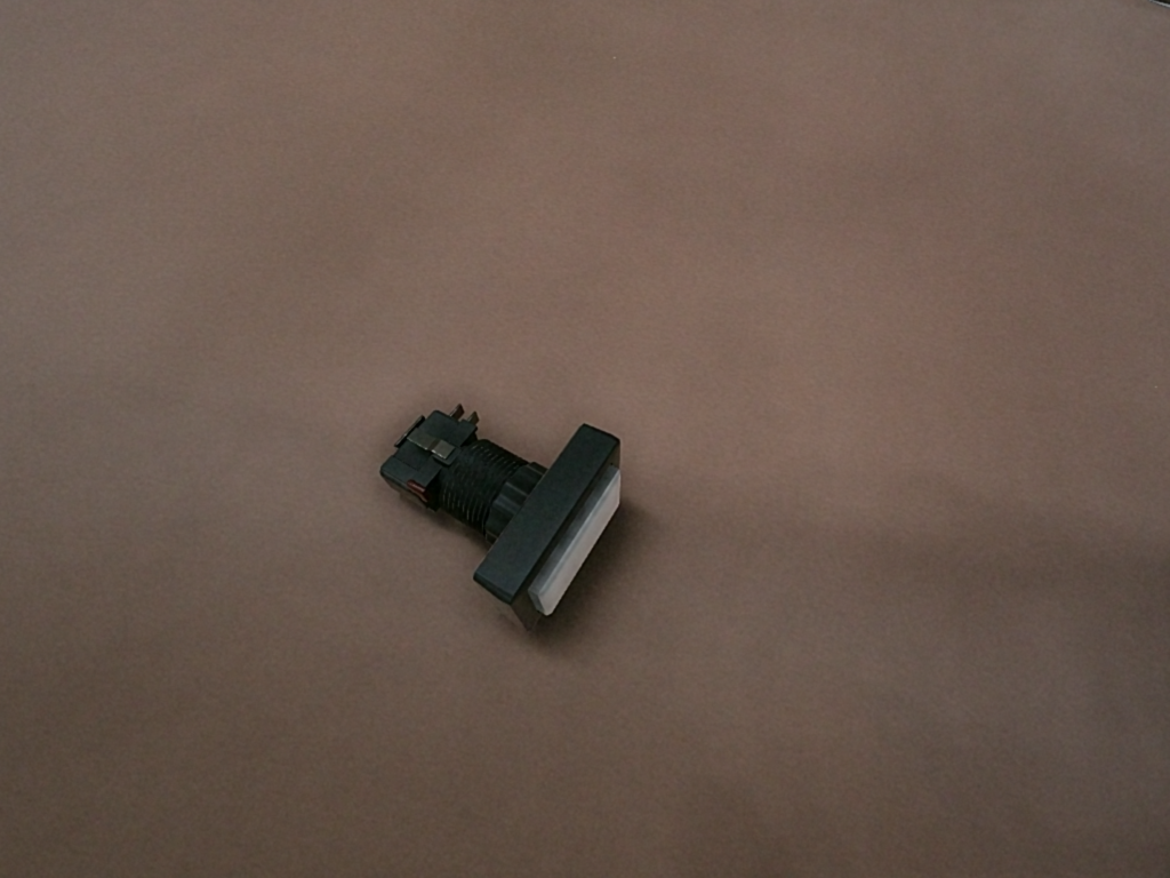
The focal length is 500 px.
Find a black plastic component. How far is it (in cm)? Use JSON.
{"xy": [462, 475], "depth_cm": 13.6}
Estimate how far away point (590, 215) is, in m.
0.220
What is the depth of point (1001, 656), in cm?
15.2
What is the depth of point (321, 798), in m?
0.120
